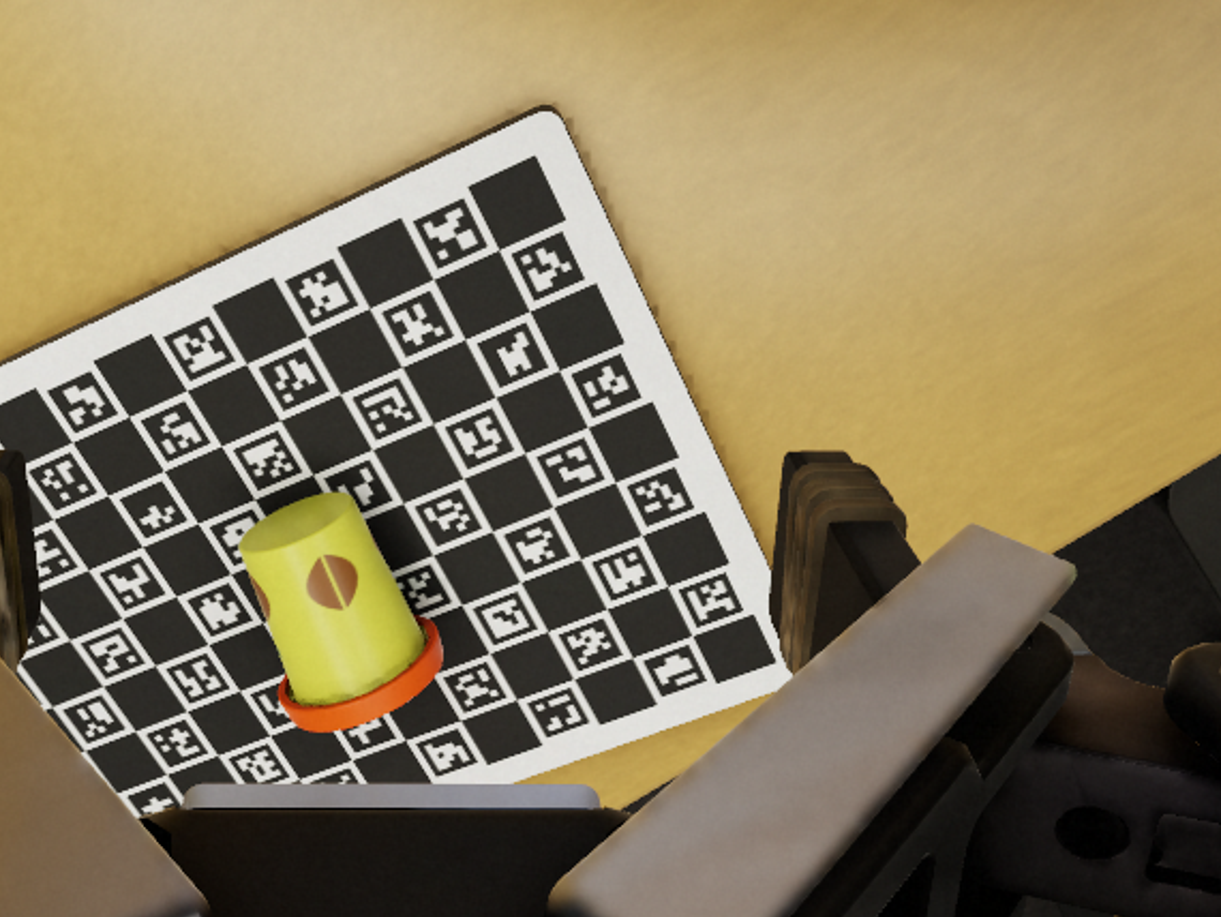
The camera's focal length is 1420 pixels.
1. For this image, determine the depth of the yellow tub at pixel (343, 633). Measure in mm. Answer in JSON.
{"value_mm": 400}
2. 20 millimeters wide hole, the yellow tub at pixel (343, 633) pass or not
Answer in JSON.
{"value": false}
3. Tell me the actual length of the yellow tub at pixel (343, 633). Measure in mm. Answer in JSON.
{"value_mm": 59}
